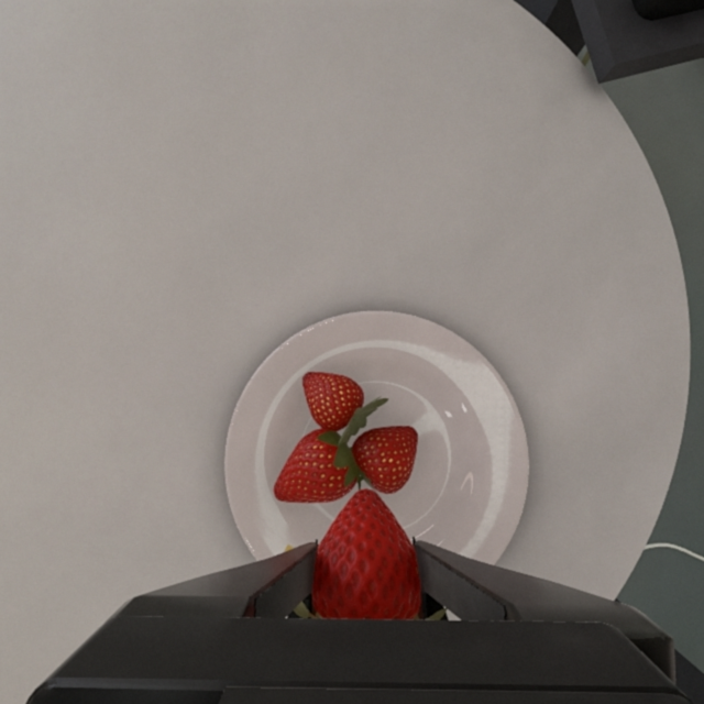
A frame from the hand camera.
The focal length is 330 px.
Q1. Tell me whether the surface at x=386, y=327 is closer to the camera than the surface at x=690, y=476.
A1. yes

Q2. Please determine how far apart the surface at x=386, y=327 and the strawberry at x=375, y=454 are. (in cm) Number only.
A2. 6.5

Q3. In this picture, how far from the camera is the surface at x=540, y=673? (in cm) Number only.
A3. 3.4

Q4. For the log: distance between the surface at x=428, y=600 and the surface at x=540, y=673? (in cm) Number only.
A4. 7.4

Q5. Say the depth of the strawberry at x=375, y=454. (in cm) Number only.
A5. 15.2

